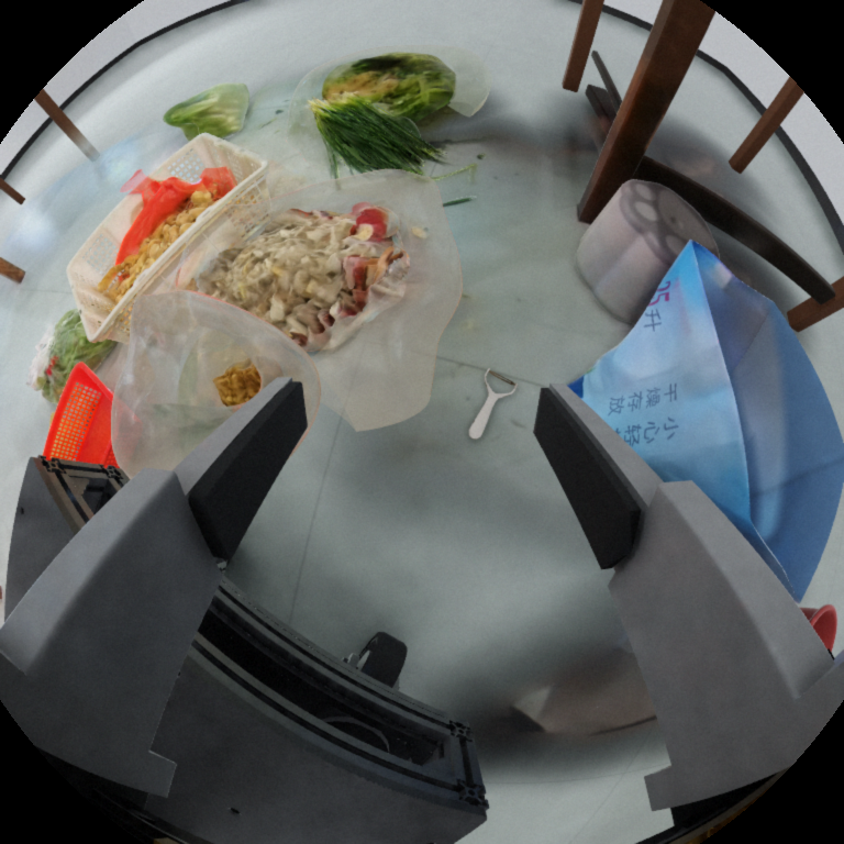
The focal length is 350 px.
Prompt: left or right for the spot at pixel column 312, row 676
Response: Left

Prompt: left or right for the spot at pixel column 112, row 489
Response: Left

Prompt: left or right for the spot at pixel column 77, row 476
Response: Left

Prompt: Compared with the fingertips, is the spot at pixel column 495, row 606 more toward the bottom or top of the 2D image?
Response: Bottom

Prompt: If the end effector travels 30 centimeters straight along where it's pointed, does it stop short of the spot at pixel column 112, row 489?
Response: No

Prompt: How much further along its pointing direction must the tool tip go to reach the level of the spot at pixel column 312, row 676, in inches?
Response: About 1.5 inches

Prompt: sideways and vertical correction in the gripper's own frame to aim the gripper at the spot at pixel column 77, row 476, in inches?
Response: Left 13.8 inches; down 4.7 inches

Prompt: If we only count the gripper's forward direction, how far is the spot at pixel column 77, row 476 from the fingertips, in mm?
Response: About 99 millimeters

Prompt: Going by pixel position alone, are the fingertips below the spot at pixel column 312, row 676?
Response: No

